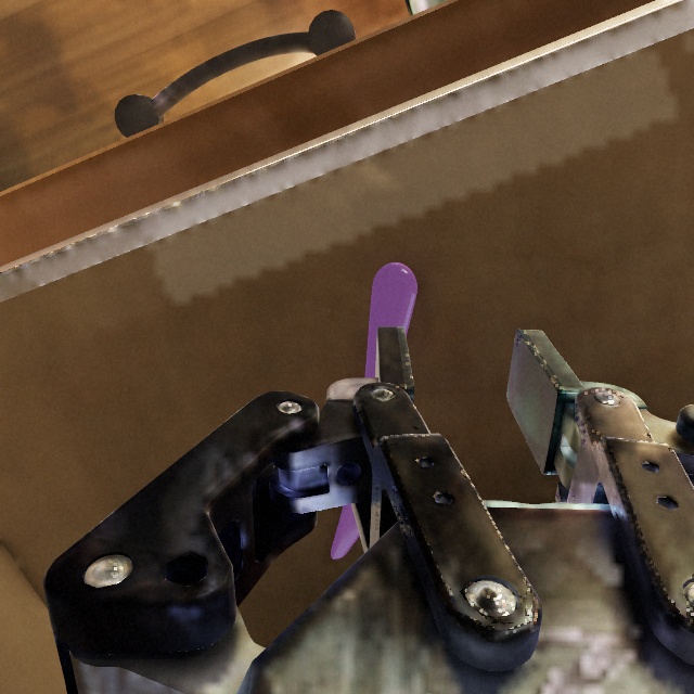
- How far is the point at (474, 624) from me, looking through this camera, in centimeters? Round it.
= 7
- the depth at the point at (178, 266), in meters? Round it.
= 0.31
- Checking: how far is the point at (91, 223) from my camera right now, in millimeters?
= 187
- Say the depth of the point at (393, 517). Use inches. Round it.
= 4
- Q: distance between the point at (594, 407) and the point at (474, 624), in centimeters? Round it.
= 7
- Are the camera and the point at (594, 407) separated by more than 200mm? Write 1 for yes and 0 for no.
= 0
